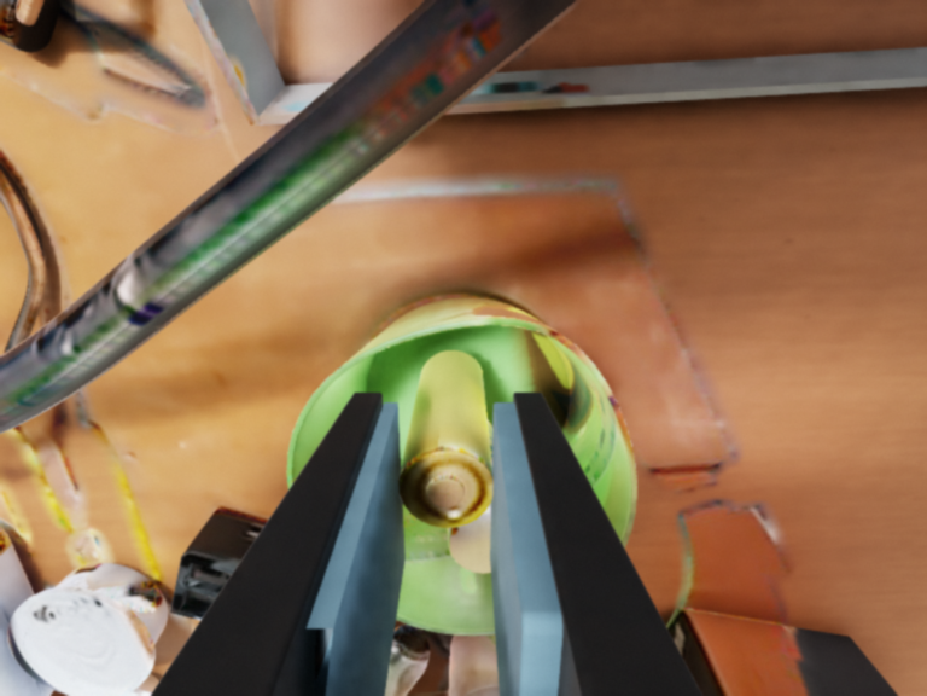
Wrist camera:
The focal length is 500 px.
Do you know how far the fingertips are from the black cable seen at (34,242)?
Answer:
0.115 m
